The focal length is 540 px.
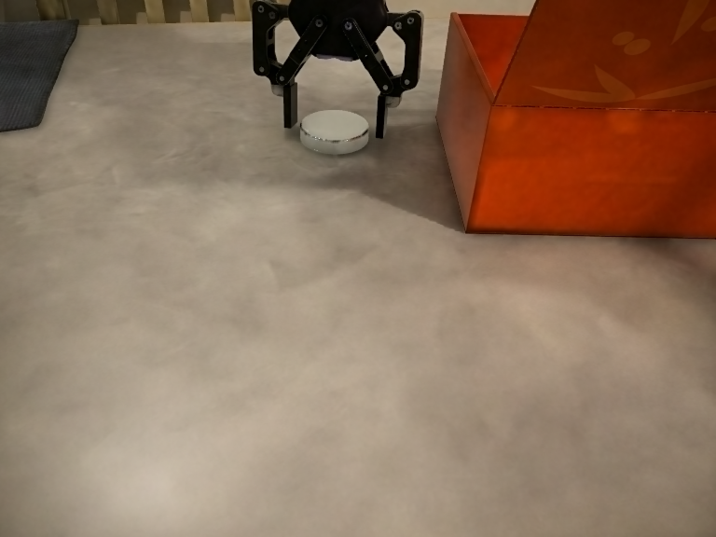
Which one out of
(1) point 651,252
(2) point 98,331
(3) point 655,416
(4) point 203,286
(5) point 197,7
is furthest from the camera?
(5) point 197,7

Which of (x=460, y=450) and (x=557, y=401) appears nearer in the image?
(x=460, y=450)

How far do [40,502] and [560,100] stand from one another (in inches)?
13.63

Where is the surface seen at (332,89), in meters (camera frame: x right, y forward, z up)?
(-0.028, 0.593, 0.196)

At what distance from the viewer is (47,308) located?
1.089 feet

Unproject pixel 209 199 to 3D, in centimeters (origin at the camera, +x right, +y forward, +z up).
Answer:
(-11.7, 42.6, 5.4)

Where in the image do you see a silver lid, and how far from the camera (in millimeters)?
(336, 127), 494 millimeters

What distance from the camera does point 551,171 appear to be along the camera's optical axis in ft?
1.20

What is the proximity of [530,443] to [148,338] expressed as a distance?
218 mm

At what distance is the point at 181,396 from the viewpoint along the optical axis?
0.29m

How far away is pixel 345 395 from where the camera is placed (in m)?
0.29

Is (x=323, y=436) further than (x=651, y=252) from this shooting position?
No

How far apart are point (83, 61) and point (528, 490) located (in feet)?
2.12

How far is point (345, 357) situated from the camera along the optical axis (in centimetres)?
31.0

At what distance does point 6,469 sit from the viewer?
25.3 cm

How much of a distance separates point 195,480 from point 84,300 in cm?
15.0

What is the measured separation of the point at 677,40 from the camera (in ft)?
0.92

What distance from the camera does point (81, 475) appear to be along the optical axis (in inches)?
9.92
